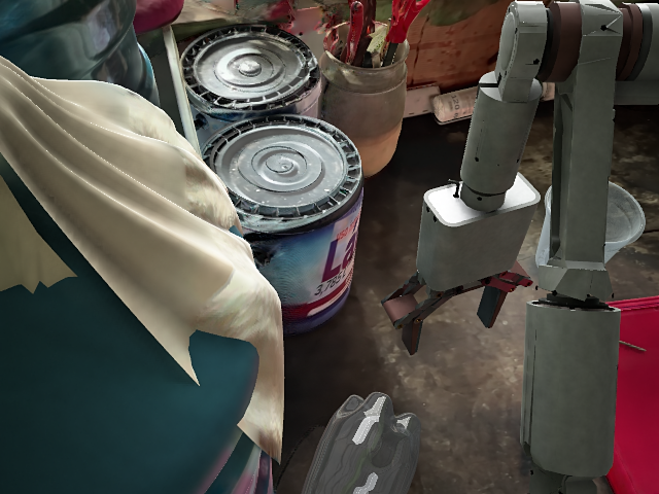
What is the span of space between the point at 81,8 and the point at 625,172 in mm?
804

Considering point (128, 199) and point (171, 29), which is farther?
point (171, 29)

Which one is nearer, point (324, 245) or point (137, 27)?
point (324, 245)

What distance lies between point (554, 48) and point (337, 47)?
1.565ft

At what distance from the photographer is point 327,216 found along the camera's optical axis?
1.783 ft

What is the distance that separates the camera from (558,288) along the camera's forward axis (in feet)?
1.075

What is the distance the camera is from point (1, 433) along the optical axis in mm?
196

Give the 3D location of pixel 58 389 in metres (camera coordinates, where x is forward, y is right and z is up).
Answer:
(0.205, -0.099, -0.052)

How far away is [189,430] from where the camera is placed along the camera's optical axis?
0.230 metres

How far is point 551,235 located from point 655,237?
21.32 inches

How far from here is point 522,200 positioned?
43.3 centimetres

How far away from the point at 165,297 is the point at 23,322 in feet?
0.175

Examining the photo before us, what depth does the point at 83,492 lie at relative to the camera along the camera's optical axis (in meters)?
0.205

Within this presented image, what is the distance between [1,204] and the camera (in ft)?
0.649

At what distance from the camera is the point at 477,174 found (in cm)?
40.0

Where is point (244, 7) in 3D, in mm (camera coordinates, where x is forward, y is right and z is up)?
(714, -108, 304)

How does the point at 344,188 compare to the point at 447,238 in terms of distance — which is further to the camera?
the point at 344,188
